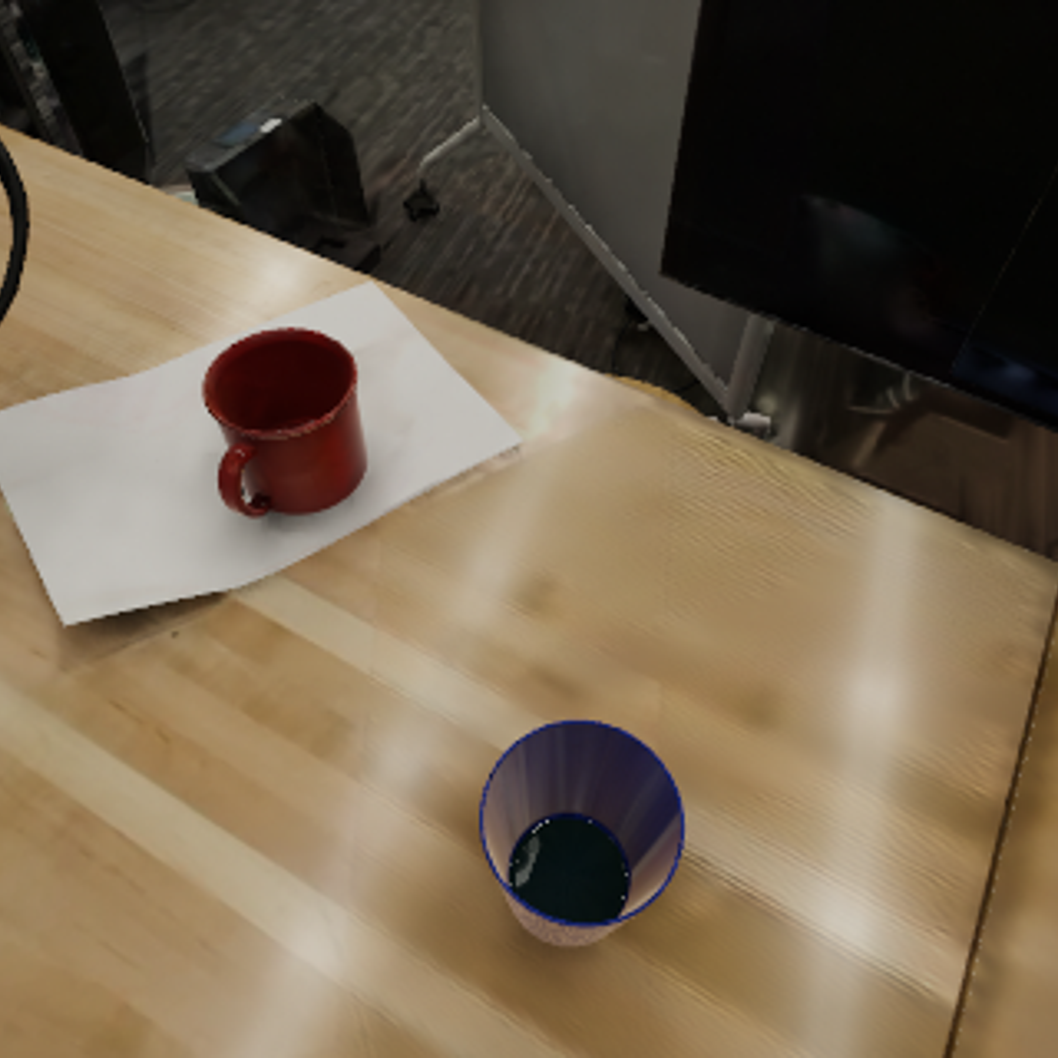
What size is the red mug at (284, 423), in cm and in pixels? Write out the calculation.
True size ≈ 11.3 cm
Opposite edges: (272, 331), (296, 515)
Apparent size = √((296 − 272)² + (515 − 331)²) = 186 px
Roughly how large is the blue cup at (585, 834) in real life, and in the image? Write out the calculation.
True size ≈ 9.3 cm
Opposite edges: (521, 737), (637, 912)
Apparent size = √((637 − 521)² + (912 − 737)²) = 210 px
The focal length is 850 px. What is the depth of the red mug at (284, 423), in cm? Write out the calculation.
Depth = focal length × true size ÷ apparent size = 850 × 11.3 ÷ 186 = 51.6 cm
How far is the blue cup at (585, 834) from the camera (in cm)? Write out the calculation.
Depth = focal length × true size ÷ apparent size = 850 × 9.3 ÷ 210 = 37.6 cm
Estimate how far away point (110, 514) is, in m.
0.53
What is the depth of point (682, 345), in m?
1.70
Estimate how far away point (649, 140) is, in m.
1.56
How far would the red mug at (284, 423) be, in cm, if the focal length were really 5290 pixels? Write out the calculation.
Depth = focal length × true size ÷ apparent size = 5290 × 11.3 ÷ 186 = 321.4 cm
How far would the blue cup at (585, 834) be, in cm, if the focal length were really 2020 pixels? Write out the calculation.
Depth = focal length × true size ÷ apparent size = 2020 × 9.3 ÷ 210 = 89.5 cm
